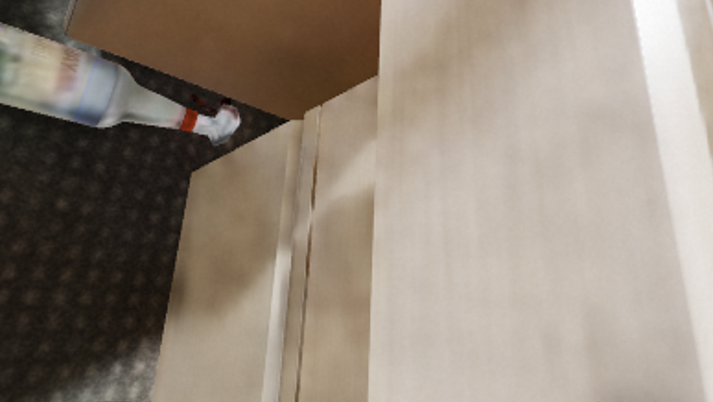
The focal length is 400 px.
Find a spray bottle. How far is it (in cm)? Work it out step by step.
Pixel: (72, 85)
Endpoints: (75, 121), (96, 57)
Span in pixels = √((96 − 75)² + (121 − 57)²) = 67 px
Physical span ≈ 8.0 cm
Depth = focal length × physical span ÷ span in pixels = 400 × 8.0 ÷ 67 = 47.8 cm
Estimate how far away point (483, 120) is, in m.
0.12
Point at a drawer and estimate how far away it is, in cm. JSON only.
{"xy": [231, 268], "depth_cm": 37.7}
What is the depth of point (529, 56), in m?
0.12
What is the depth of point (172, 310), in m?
0.47
